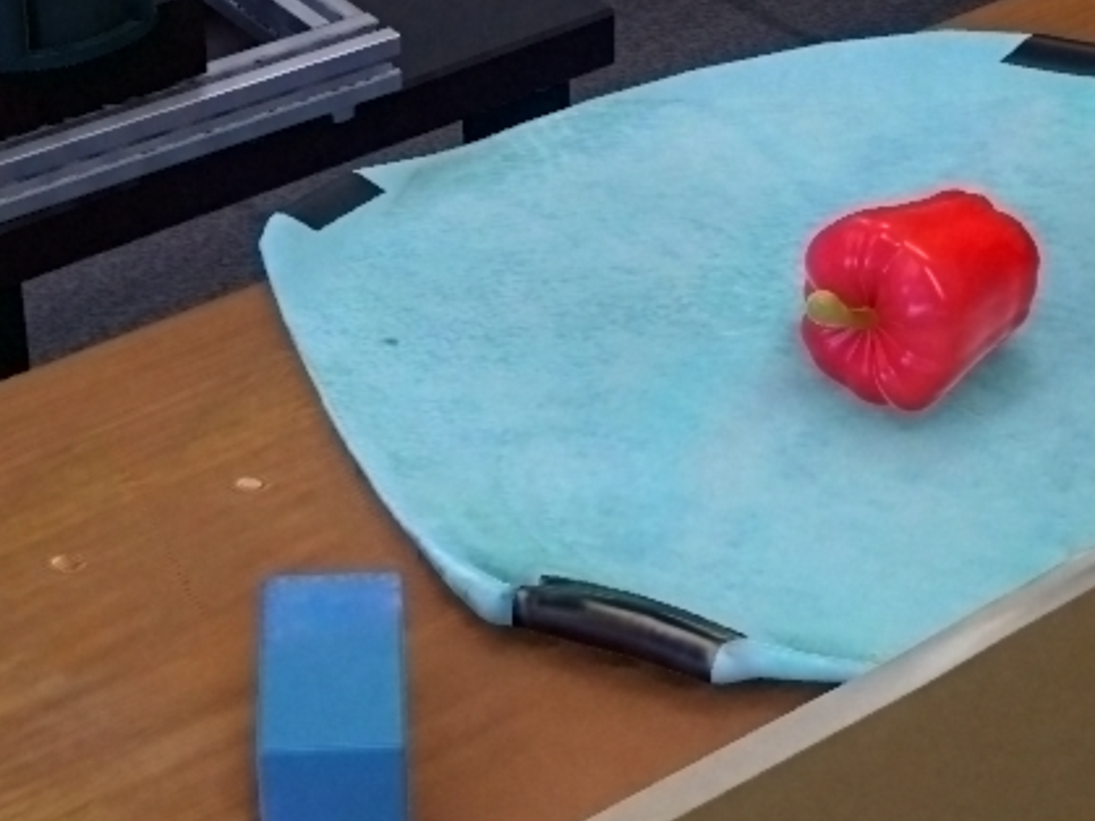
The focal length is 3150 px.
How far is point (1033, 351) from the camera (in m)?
0.813
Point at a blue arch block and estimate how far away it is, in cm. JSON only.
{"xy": [307, 634], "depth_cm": 66.9}
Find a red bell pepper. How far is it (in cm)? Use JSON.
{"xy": [913, 333], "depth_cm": 76.8}
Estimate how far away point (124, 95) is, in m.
0.944
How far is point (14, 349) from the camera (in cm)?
151.5
